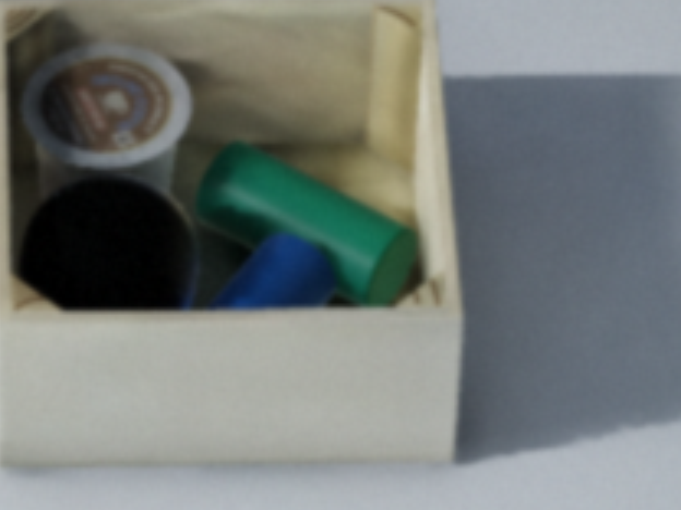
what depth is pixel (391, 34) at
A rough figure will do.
Along the camera's viewing axis, pixel (391, 34) is 1.9 meters out.
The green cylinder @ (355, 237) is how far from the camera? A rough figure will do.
The distance between the lens and the green cylinder @ (355, 237) is 1.9 meters.
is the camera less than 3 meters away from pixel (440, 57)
yes
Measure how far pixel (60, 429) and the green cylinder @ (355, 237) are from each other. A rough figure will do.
The distance of pixel (60, 429) from the green cylinder @ (355, 237) is about 0.1 meters.
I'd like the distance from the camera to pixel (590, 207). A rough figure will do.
Looking through the camera, pixel (590, 207) is about 1.9 meters away.
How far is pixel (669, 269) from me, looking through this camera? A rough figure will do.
Relative to the camera, pixel (669, 269) sits at a depth of 1.9 meters.
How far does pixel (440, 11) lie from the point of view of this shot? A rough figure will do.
The range from the camera to pixel (440, 11) is 2.0 meters.
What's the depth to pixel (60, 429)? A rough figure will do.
Pixel (60, 429) is at a depth of 1.8 meters.
